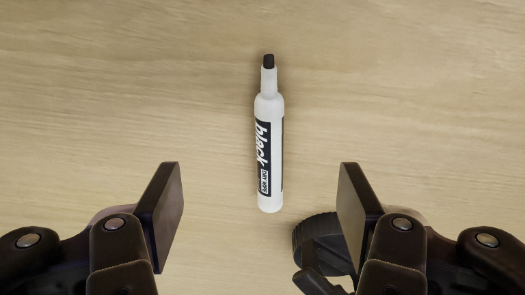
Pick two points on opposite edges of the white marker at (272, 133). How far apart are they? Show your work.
Physical span: about 1.7 cm
Endpoints: (255, 133), (284, 133)
Span in the image = 284 - 255 = 29 px
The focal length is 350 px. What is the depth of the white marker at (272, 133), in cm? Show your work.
Depth = focal length * physical span / span in the image = 350 * 1.7 / 29 = 20.5 cm
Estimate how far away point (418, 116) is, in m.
0.207
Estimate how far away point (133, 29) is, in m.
0.174
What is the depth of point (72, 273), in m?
0.083
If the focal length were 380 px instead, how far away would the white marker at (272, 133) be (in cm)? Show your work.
Depth = focal length * physical span / span in the image = 380 * 1.7 / 29 = 22.3 cm
